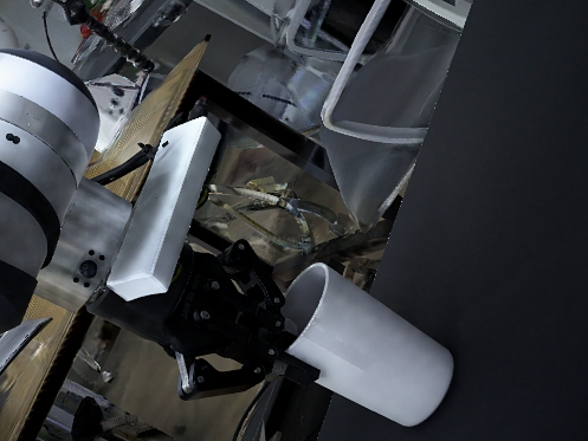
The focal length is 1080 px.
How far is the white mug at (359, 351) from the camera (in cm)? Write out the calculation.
Actual span ~ 7.6 cm
Endpoints: (332, 391), (390, 308)
Apparent span = sqrt((390 - 332)**2 + (391 - 308)**2) = 101 px
Depth = focal length * actual span / apparent span = 1080 * 7.6 / 101 = 81.3 cm
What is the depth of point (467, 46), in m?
1.134
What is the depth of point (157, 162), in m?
0.723
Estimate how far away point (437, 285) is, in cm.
92.2
